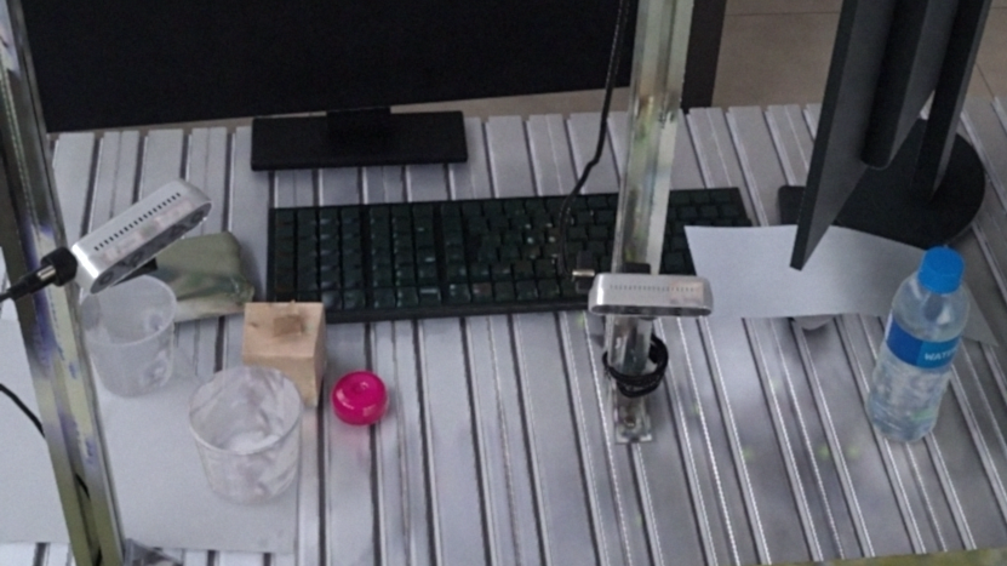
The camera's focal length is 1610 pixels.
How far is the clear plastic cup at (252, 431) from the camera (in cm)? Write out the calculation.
True size: about 10.1 cm
Edges: (228, 368), (276, 495)
Size in the image = sqrt((276 - 228)^2 + (495 - 368)^2) = 136 px
Depth = focal length * true size / size in the image = 1610 * 10.1 / 136 = 119.6 cm
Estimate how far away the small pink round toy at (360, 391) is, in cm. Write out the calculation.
True size: about 4.4 cm
Edges: (360, 370), (360, 426)
Size in the image = 426 - 370 = 56 px
Depth = focal length * true size / size in the image = 1610 * 4.4 / 56 = 126.5 cm
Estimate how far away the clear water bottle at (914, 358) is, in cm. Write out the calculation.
True size: about 5.6 cm
Edges: (879, 348), (951, 369)
Size in the image = sqrt((951 - 879)^2 + (369 - 348)^2) = 75 px
Depth = focal length * true size / size in the image = 1610 * 5.6 / 75 = 120.2 cm
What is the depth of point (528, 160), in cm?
153.2
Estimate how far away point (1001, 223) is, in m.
1.504
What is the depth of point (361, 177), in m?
1.496
